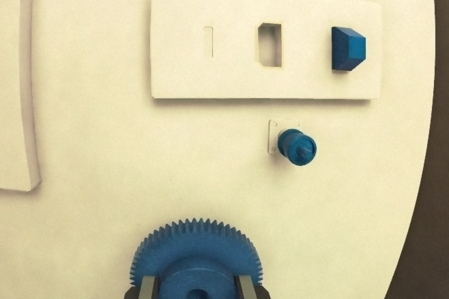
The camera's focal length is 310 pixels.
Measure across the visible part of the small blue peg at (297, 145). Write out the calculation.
Real span ≈ 1.3 cm
Endpoints: (287, 158), (306, 135)
Span in pixels = √((306 - 287)² + (158 - 135)²) = 30 px
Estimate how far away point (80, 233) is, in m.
0.159
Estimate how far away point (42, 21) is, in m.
0.141
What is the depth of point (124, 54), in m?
0.144
